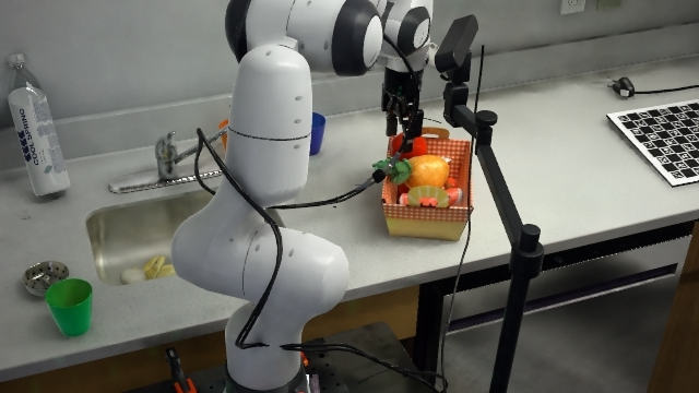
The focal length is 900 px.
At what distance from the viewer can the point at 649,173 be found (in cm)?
205.1

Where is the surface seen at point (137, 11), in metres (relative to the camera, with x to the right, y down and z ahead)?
(-0.454, -0.396, 1.932)

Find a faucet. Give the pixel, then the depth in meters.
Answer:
(164,150), 1.919 meters

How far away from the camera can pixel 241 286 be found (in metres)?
1.21

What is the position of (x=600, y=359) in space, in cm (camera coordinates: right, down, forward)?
(58.3, 37.9, 210.0)

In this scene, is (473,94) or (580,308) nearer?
(580,308)

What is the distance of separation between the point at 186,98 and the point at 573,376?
3.624 feet

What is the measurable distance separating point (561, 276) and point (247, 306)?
81.7cm

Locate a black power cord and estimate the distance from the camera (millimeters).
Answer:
(617, 87), 2349 millimeters

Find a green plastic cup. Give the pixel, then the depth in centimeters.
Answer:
(64, 295), 158.8 centimeters

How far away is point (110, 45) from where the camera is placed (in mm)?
1951

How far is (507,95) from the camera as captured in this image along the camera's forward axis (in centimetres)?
234.6

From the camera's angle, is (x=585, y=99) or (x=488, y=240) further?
(x=585, y=99)

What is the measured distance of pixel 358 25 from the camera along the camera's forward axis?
115.6cm

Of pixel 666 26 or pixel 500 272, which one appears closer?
pixel 500 272

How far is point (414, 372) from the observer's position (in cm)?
152.8

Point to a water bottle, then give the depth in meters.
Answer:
[47,143], 1.872 meters

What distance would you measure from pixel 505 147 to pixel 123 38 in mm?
901

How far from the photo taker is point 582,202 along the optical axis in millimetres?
1948

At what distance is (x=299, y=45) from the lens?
1.18 meters

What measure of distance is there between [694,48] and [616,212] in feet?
2.89
